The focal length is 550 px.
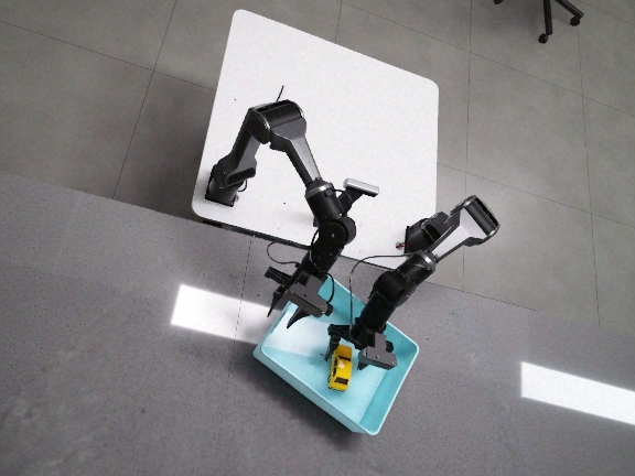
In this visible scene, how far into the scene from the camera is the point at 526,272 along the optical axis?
9.073 ft

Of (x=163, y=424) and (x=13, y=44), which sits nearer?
(x=163, y=424)

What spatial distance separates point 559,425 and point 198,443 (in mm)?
963

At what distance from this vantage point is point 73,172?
6.741ft

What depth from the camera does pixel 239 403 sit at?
1.188 meters

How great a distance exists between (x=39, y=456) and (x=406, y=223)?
3.692 ft

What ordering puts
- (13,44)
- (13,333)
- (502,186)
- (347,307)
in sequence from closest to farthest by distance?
(13,333) → (347,307) → (13,44) → (502,186)

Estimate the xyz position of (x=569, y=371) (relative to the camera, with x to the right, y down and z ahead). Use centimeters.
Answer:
(69.8, 37.3, 157.0)

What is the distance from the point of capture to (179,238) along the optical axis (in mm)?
1259

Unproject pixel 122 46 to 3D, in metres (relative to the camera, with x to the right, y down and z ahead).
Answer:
(-0.845, -0.831, 2.320)

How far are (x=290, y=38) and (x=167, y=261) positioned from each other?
34.83 inches

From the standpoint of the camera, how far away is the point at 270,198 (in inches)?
59.20

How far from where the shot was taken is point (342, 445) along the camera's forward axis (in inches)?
49.08

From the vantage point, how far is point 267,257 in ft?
4.363

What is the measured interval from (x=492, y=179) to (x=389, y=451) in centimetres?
193.9

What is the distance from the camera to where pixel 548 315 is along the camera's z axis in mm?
1609

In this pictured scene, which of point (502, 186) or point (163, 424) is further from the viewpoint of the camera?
point (502, 186)
